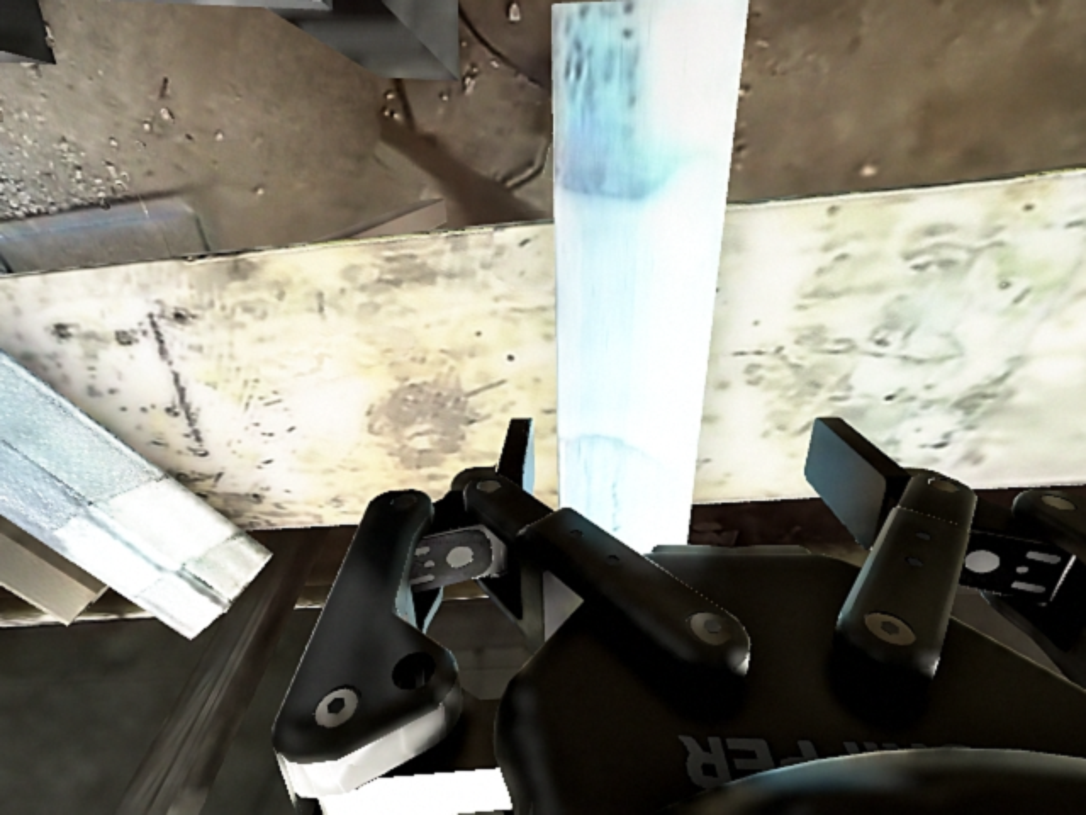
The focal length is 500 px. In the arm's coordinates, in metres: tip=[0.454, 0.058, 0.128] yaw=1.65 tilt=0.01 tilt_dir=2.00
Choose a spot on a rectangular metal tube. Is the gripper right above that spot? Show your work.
Rectangular metal tube: pixel (640, 301)
Where the gripper would land: (632, 354)
Error right in the image ≈ 0.003 m
Error up in the image ≈ 0.027 m
Image right, in the arm's axes = (cos(yaw), sin(yaw)) = (cos(1.65), sin(1.65)) = (-0.079, 0.997)
Image up, in the arm's axes = (-sin(yaw), cos(yaw)) = (-0.997, -0.079)
Move = error right × image right + error up × image up = 0.003 × (-0.079, 0.997) + 0.027 × (-0.997, -0.079) = (-0.027, 0.001) m
Goal = tip + move = (0.454, 0.058) + (-0.027, 0.001) = (0.427, 0.059) m
Length of the move = √((-0.027)² + 0.001²) = 0.027 m
Lined up (within 0.02 m)? 0.027 ≥ 0.02, so no
